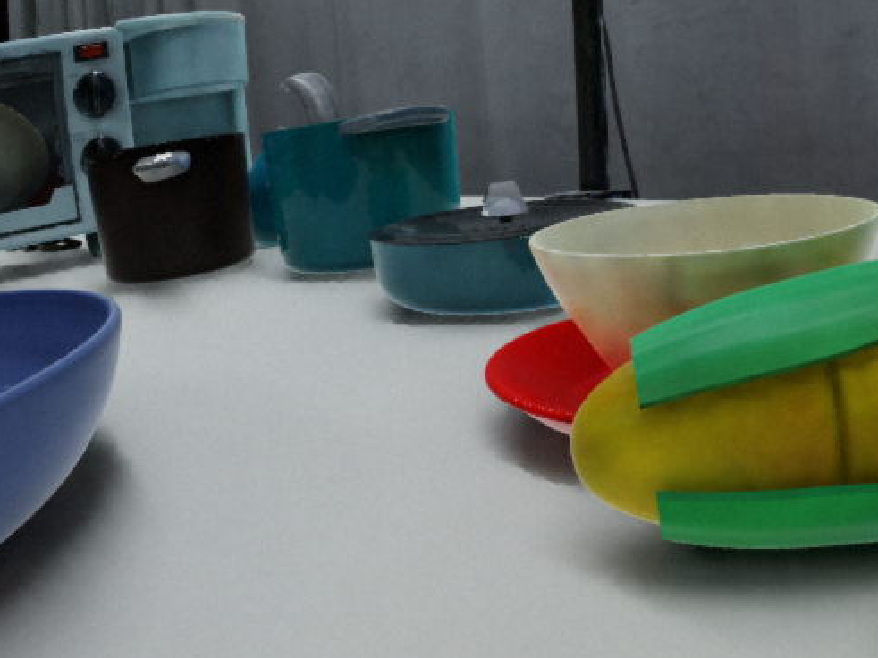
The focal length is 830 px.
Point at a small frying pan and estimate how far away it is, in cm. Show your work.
Pixel: (431, 290)
Edges: (464, 243), (467, 314)
Apparent size = √((467 − 464)² + (314 − 243)²) = 71 px
True size ≈ 2.7 cm
Distance = focal length × true size / apparent size = 830 × 2.7 / 71 = 31.6 cm
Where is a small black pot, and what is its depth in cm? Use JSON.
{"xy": [147, 208], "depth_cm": 47.2}
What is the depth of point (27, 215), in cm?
61.5
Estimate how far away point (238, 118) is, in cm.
79.8
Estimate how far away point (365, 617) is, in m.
0.12
